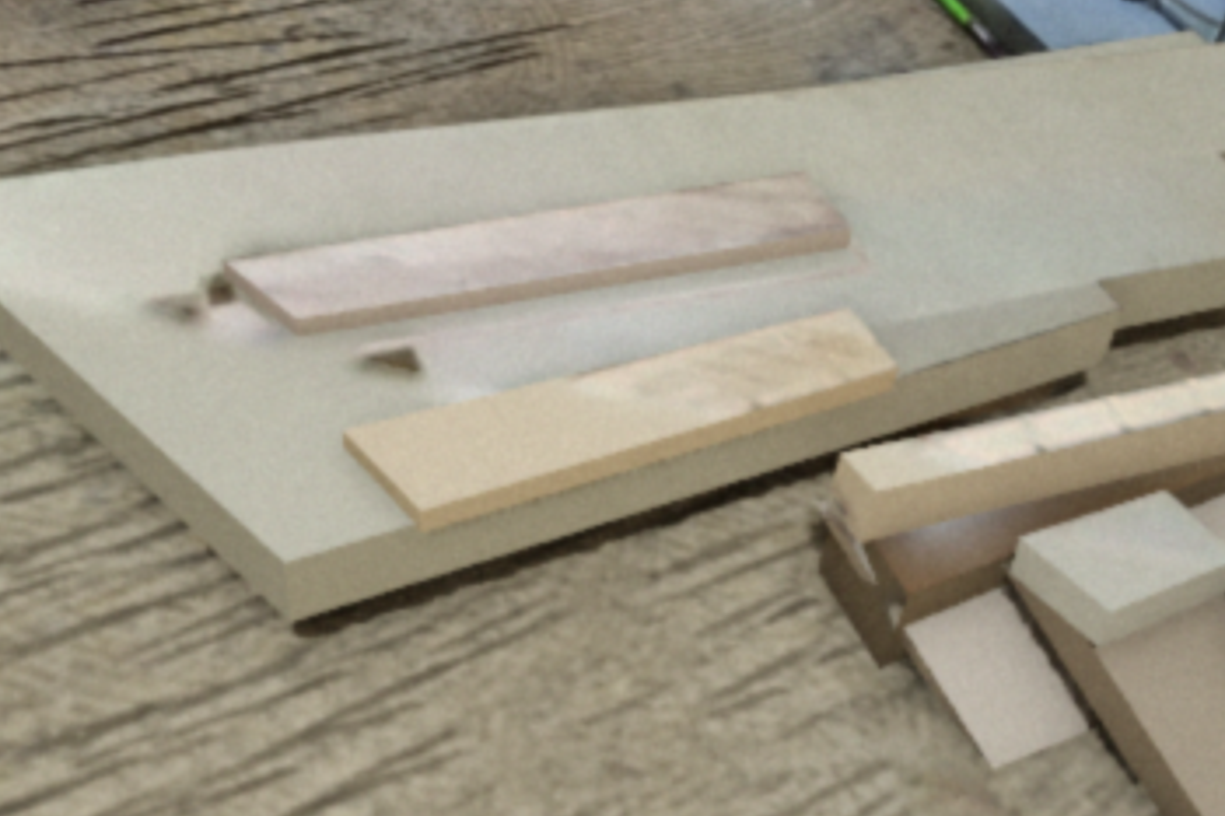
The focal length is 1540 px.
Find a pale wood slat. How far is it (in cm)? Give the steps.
Position in the image: (642, 422)
Edge pixels: (376, 483), (888, 355)
Apparent size = √((888 - 376)² + (483 - 355)²) = 528 px
True size ≈ 16.1 cm
Depth = focal length · true size / apparent size = 1540 · 16.1 / 528 = 47.0 cm
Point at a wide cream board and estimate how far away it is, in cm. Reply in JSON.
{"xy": [1090, 208], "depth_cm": 57.2}
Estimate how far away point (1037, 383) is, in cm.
54.1
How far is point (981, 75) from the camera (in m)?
0.62
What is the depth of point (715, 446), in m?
0.47
